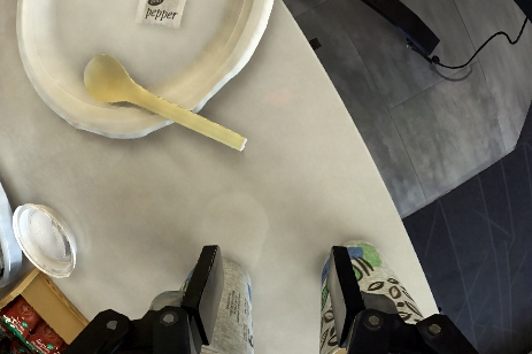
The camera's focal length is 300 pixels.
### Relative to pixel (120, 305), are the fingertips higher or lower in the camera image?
In the camera image, the fingertips appear higher than pixel (120, 305).

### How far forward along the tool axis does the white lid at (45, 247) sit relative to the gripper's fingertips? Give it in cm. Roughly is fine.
Estimated 11 cm.

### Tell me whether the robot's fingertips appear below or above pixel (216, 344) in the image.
The robot's fingertips appear above pixel (216, 344) in the image.

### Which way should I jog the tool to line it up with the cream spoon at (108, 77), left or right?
Easy: left.

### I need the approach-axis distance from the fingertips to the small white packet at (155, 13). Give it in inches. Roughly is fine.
4 in in the pointing direction.

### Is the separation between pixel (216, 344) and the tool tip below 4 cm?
No

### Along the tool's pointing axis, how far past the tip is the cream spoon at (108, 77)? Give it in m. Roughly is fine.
About 0.11 m.

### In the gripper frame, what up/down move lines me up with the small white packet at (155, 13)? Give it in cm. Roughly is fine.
The up/down offset of the small white packet at (155, 13) from the tool axis, in the tool frame, is 12 cm up.

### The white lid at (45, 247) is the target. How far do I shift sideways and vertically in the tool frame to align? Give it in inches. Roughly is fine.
Shift 11 in to the left and 4 in down.

